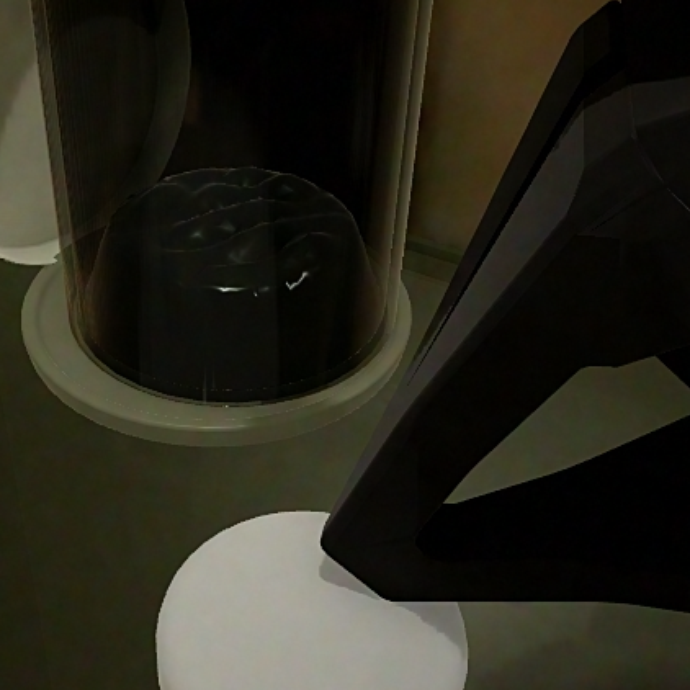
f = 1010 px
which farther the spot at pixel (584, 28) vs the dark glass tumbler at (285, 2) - The dark glass tumbler at (285, 2)
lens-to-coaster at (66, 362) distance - 19.9 cm
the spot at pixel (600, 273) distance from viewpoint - 8.7 cm
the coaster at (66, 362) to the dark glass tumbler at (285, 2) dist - 8.9 cm
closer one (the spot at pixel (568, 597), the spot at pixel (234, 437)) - The spot at pixel (568, 597)
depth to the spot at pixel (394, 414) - 12.5 cm
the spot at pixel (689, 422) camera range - 13.6 cm
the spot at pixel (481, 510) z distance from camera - 13.9 cm
